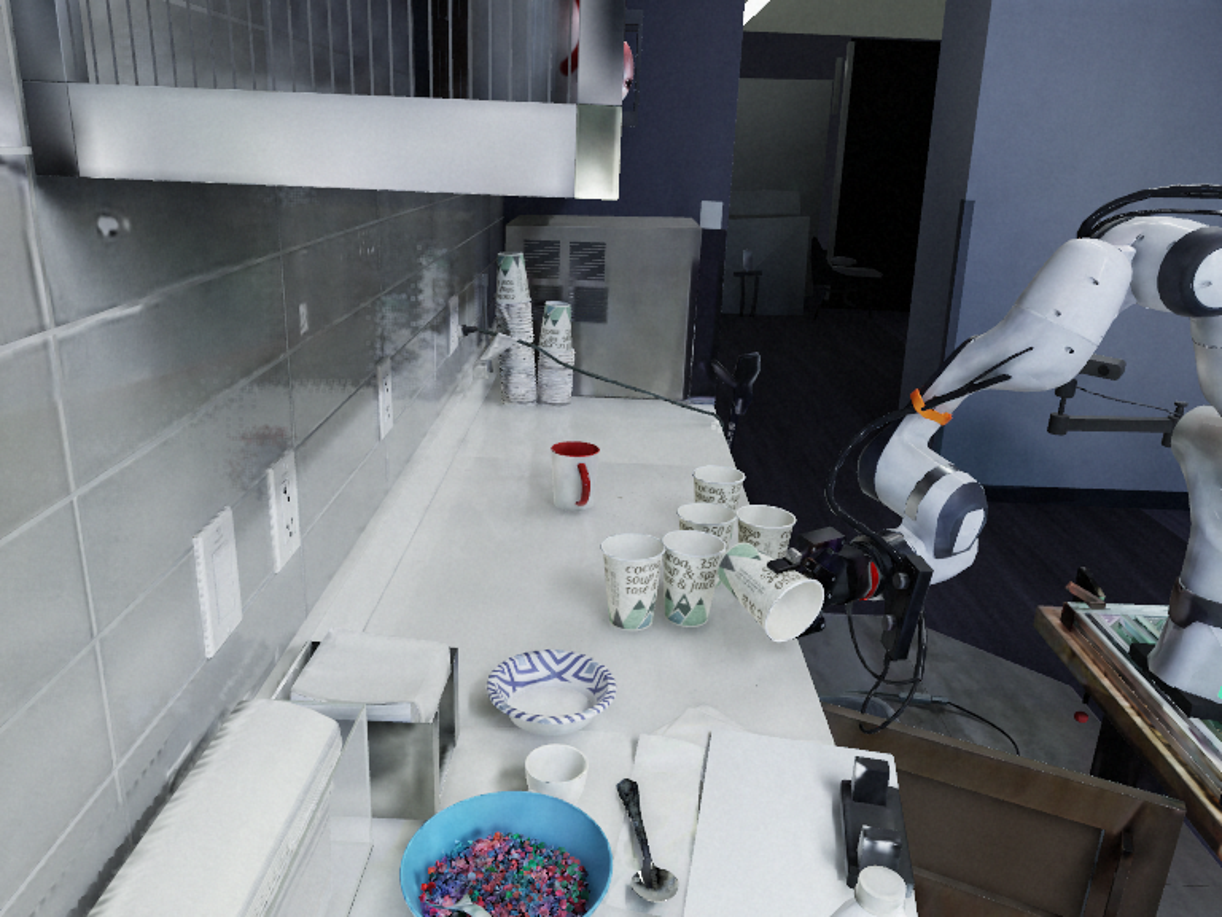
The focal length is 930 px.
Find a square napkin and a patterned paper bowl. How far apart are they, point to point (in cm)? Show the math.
Square napkin: at (330, 677), depth ~ 91.0 cm
Patterned paper bowl: at (575, 698), depth ~ 111.8 cm
Difference in the image plane ~ 24.2 cm
Depth difference = 111.8 - 91.0 = 20.8 cm
Distance = sqrt(difference in the image plane**2 + depth difference**2) = sqrt(24.2**2 + 20.8**2) = 31.9 cm
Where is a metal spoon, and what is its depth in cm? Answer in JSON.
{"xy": [656, 882], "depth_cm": 83.9}
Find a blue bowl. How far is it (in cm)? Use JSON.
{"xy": [525, 817], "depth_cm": 85.2}
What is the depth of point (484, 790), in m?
0.955
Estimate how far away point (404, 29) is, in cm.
142.6
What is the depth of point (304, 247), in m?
1.007
